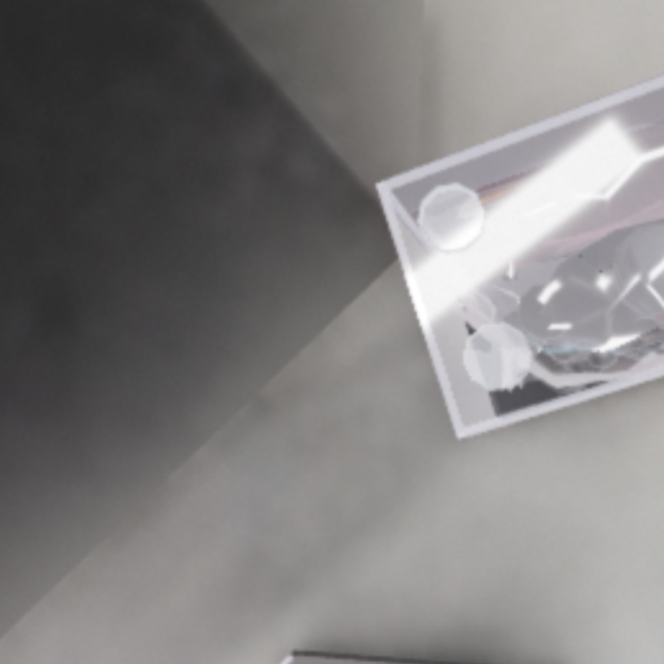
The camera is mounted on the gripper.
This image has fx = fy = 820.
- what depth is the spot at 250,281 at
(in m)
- It's about 0.154 m away.
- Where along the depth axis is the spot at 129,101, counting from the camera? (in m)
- The spot at 129,101 sits about 0.089 m away.
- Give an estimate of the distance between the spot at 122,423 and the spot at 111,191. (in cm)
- I get 7.6 cm.
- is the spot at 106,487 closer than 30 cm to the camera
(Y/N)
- Y
